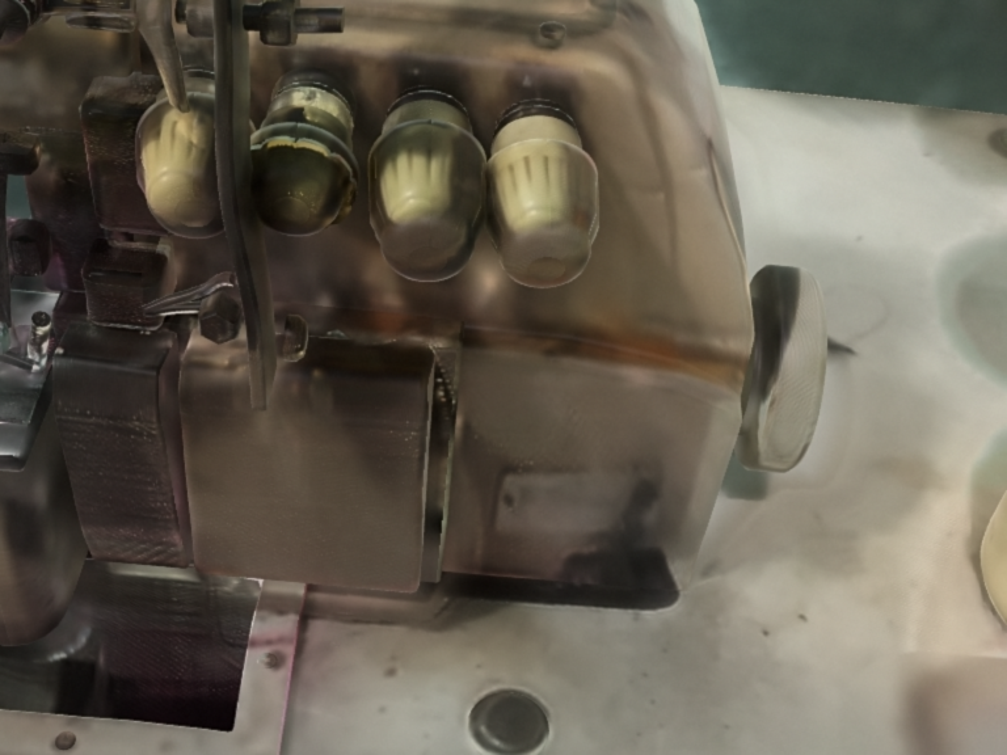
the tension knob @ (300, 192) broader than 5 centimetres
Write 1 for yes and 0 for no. 0
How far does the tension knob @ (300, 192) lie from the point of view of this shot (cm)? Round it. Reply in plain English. 33 centimetres or so.
